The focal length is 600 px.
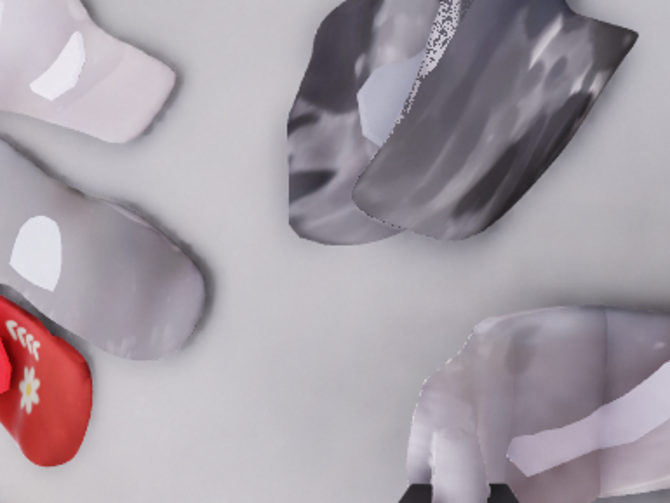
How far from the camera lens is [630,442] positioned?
157 mm

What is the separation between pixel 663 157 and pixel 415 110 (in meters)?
0.076

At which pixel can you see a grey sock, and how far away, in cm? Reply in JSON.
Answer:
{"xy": [79, 268], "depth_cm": 20.7}

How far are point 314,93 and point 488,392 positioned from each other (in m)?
0.108

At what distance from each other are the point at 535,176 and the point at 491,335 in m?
0.058

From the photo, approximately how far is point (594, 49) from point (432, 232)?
71mm

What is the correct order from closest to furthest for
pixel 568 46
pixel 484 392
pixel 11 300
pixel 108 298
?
pixel 484 392
pixel 568 46
pixel 108 298
pixel 11 300

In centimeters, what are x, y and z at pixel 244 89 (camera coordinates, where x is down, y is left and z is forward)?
(-5.2, 3.1, 19.1)

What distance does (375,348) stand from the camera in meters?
0.184

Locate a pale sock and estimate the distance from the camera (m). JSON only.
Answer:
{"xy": [519, 390], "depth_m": 0.140}

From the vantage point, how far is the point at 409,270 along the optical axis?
179 millimetres

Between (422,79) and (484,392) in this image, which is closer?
(484,392)

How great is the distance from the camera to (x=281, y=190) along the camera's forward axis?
189 millimetres

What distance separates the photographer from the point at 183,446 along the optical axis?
207mm

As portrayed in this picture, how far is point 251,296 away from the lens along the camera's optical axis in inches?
7.65

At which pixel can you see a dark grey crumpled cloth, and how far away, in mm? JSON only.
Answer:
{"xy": [475, 68], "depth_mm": 162}

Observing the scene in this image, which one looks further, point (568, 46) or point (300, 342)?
point (300, 342)

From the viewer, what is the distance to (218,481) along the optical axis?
0.668 feet

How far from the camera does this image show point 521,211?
0.555 ft

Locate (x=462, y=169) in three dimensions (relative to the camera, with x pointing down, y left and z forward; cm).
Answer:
(-2.3, -3.6, 16.5)

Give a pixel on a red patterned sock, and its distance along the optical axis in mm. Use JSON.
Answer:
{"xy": [14, 382], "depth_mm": 227}
